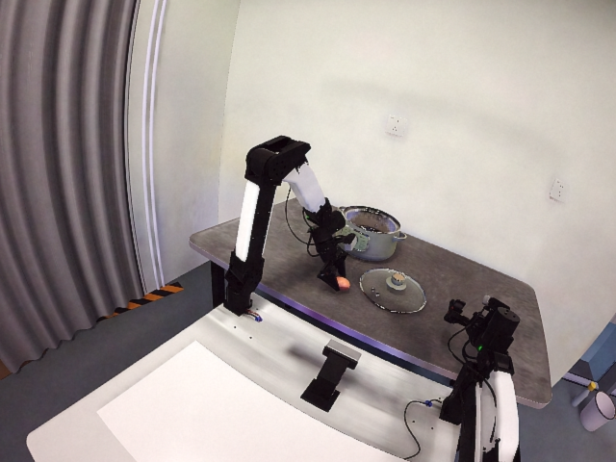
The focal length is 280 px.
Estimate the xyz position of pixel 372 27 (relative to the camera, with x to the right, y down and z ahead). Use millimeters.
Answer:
(305, -970, 1057)

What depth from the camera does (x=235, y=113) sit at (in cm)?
162.8

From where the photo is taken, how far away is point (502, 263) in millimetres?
1114

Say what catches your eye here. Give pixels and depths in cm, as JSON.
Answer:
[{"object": "clear glass lid", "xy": [388, 295], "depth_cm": 82.9}]

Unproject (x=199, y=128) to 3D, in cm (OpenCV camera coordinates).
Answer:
(-67.1, -63.6, 155.9)

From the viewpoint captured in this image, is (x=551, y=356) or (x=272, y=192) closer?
(x=272, y=192)

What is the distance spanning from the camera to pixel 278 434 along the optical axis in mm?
389

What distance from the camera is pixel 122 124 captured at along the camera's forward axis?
1.081 meters

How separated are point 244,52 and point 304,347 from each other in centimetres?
164.4

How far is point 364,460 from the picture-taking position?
1.174 feet

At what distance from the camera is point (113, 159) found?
3.678 ft

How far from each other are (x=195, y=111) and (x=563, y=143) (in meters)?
1.931

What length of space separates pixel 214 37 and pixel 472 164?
5.157ft

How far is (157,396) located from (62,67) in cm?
129.0

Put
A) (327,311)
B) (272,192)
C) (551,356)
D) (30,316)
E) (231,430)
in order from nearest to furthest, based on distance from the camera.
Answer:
(231,430)
(272,192)
(327,311)
(30,316)
(551,356)

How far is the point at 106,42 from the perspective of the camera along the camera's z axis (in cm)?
82.2

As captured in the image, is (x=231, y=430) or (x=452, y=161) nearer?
(x=231, y=430)

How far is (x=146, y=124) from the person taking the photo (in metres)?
1.230
